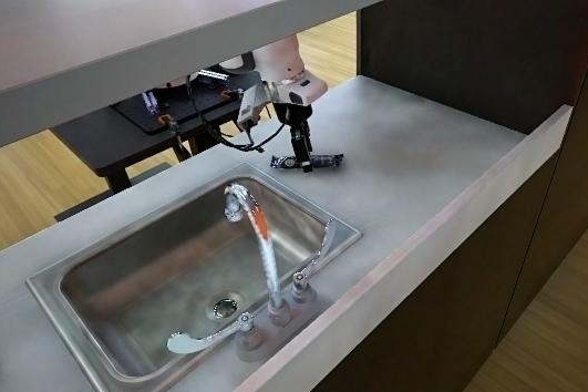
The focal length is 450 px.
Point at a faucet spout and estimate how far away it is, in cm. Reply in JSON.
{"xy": [265, 247], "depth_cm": 57.3}
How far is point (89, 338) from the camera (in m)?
0.685
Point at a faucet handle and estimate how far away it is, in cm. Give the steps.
Position in the image: (176, 341)
Edge pixels: (167, 347), (253, 322)
Size in pixels = sqrt((253 - 167)**2 + (347 - 322)**2) = 90 px
True size ~ 11.5 cm
Distance from the camera = focal length * true size / size in pixels = 450 * 11.5 / 90 = 57.5 cm
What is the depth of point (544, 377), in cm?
151.8
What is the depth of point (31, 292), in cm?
76.2
